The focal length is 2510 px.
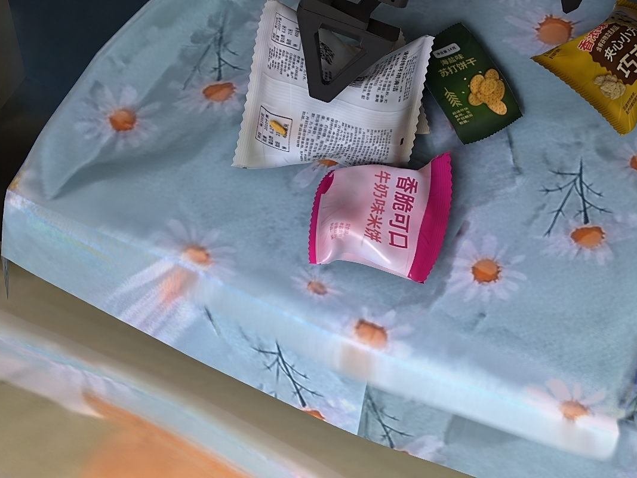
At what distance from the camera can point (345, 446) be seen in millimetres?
1793

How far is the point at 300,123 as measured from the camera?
67.36 inches

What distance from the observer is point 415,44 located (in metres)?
1.706

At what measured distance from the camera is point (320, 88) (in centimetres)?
166.4

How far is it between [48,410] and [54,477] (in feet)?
0.170

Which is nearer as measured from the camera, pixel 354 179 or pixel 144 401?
pixel 354 179

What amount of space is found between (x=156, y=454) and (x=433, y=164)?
286 millimetres

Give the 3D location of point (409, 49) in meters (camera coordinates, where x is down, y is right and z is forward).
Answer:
(-0.128, 0.062, 1.704)

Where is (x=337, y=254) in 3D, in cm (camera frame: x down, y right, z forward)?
(1.0, 1.3, 168.2)

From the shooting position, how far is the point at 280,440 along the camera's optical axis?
179.1cm

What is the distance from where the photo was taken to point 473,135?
1764 mm

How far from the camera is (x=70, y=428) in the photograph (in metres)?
1.795

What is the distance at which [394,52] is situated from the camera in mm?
1709

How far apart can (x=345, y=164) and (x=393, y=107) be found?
0.056 m

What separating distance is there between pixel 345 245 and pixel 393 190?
0.052m
